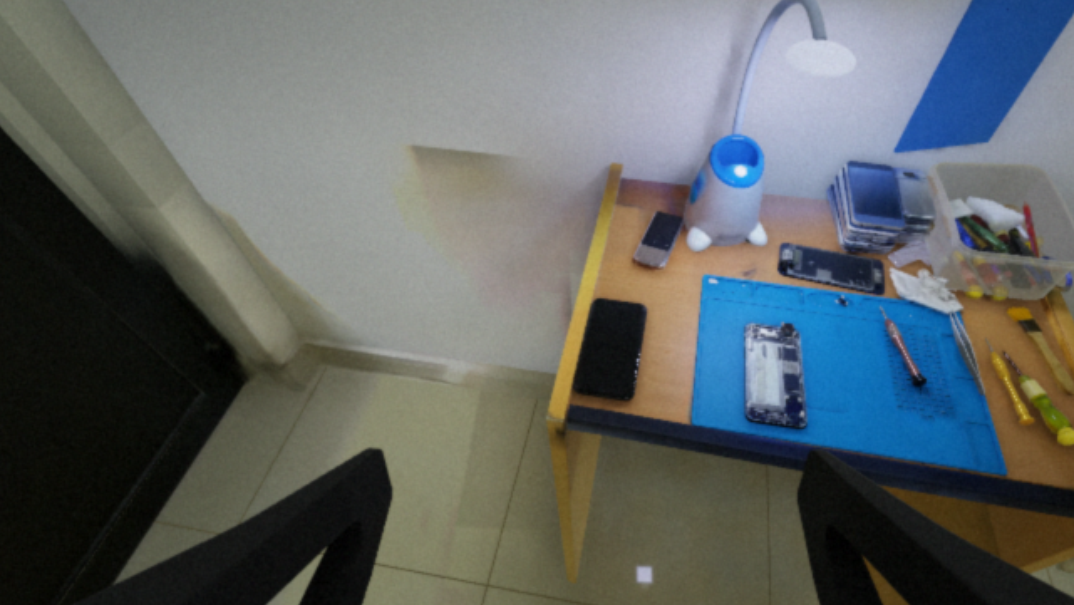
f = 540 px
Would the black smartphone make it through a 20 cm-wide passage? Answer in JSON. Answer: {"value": true}
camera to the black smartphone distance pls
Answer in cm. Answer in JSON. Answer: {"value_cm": 63.5}
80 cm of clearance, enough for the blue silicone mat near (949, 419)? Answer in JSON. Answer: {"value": true}
